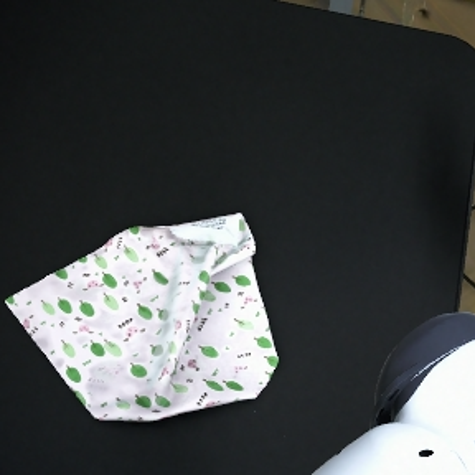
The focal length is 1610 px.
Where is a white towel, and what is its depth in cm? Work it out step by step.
Pixel: (117, 307)
Opposite edges: (39, 347), (260, 297)
Size in the image = sqrt((260 - 39)^2 + (347 - 297)^2) = 227 px
Actual size ≈ 24.4 cm
Depth = focal length * actual size / size in the image = 1610 * 24.4 / 227 = 173.1 cm
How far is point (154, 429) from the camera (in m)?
1.677
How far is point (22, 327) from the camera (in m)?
1.718
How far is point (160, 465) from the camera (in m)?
1.656
